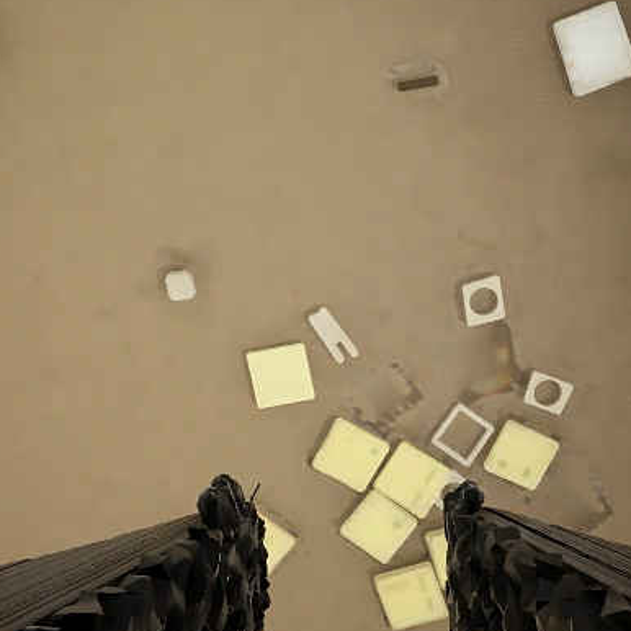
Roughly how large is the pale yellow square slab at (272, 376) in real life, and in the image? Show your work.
True size ≈ 1.4 cm
Opposite edges: (251, 381), (308, 370)
Apparent size = √((308 − 251)² + (381 − 370)²) = 58 px
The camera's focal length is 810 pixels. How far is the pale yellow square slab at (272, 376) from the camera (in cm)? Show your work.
Depth = focal length × true size / apparent size = 810 × 1.4 / 58 = 19.6 cm
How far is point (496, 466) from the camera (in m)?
0.20
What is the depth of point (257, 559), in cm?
8.3
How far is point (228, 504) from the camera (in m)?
0.07
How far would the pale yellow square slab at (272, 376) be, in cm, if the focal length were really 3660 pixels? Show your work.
Depth = focal length × true size / apparent size = 3660 × 1.4 / 58 = 88.3 cm
